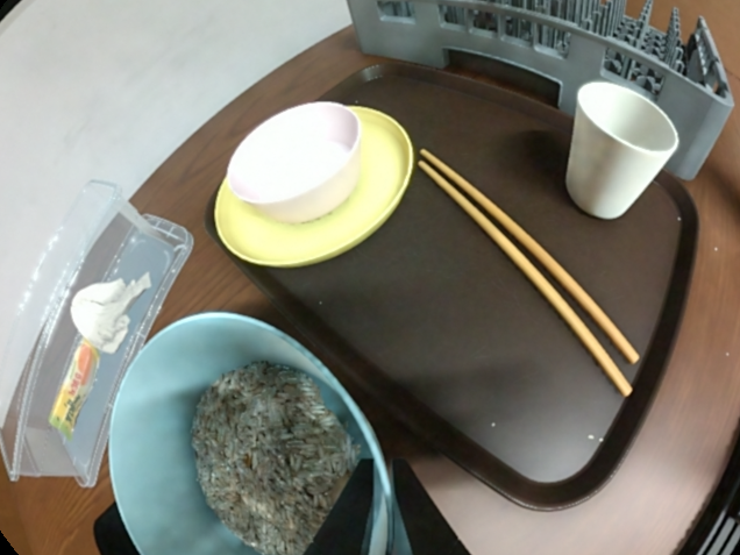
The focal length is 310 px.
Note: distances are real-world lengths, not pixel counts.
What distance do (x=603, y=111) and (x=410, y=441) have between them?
27.1cm

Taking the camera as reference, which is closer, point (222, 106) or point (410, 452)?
point (410, 452)

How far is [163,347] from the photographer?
10.3 centimetres

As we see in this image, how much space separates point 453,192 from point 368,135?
0.11 m

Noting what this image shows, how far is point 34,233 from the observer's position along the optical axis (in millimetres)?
275

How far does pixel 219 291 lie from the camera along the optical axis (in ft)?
0.84

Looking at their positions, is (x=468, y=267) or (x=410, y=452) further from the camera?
(x=468, y=267)

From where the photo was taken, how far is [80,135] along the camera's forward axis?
0.27 meters

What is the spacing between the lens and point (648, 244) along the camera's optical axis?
0.582 feet

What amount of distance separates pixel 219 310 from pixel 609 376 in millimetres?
297

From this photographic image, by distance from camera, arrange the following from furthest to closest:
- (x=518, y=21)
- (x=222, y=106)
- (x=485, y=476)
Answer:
(x=222, y=106)
(x=518, y=21)
(x=485, y=476)

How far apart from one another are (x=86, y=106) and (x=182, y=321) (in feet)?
1.43

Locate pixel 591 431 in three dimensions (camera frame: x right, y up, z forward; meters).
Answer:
(0.134, -0.095, 0.142)

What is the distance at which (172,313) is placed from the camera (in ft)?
0.86

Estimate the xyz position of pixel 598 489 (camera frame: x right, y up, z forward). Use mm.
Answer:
(127, -120, 115)

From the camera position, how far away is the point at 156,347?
10.1 centimetres

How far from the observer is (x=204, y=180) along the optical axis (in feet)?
1.11
